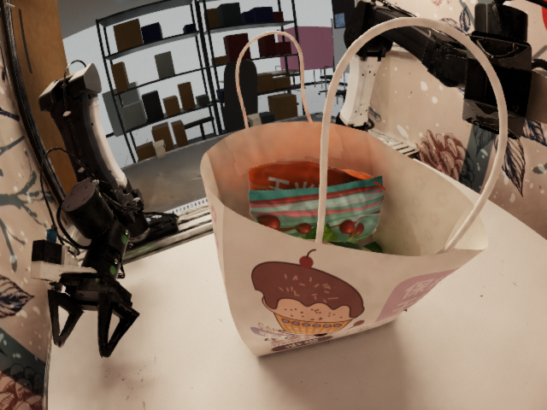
Q1. How far is the surface at 350,289 from me, looking through this camera (inches)? Digits only.
A1. 5.3

Q2. If I'm looking through this camera, how far away is the surface at 416,355 (inches)? Digits only.
A2. 10.5

Q3. How far is it from the white paper bag seen at 287,309 over to the surface at 284,397 (inches)? Digits only.
A3. 8.0

Q4. Is the surface at 482,73 farther from the camera than the surface at 273,359, or is it the other way around?
A4. surface at 273,359

Q5. Estimate the distance that separates the surface at 273,359 and the surface at 350,289. In inches, please. Digits only.
A5. 9.5

Q6. In this image, is the white paper bag seen at 287,309 over 4.4 inches away from the camera?
A6. yes

